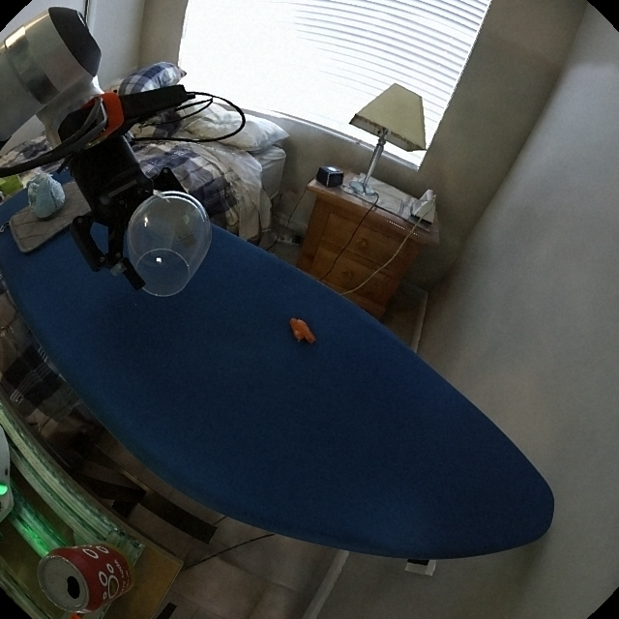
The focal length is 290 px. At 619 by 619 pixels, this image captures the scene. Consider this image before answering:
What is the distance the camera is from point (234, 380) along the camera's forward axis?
12.22 inches

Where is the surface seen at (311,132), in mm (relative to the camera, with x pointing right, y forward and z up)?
(14, 1464, 1037)

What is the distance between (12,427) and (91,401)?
0.586 ft

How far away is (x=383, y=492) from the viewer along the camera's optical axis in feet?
0.858

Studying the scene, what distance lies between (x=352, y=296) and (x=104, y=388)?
1396 mm

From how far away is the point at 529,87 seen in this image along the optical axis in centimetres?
78.1

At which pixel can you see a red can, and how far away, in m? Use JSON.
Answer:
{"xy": [116, 562], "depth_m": 0.154}

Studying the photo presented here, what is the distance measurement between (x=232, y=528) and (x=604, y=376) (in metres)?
1.195

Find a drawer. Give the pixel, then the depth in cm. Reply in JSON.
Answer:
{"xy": [323, 261], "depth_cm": 149.3}

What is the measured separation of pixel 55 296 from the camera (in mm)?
311

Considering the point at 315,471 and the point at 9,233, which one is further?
the point at 9,233

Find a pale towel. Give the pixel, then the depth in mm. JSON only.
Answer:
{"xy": [41, 200], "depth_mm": 346}

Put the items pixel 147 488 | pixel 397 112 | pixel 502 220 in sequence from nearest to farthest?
pixel 147 488
pixel 397 112
pixel 502 220

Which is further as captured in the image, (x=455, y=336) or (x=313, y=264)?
(x=313, y=264)

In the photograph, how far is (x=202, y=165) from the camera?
1009 mm

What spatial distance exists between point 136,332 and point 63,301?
0.486 feet

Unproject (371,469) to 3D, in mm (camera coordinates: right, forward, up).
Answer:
(69, 277, -176)

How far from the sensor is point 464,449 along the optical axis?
0.307 meters

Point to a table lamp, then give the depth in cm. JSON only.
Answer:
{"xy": [379, 115], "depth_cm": 87.1}

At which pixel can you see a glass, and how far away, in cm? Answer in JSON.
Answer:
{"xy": [161, 227], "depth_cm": 22.5}

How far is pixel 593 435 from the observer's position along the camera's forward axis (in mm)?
261

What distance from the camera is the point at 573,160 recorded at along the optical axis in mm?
546
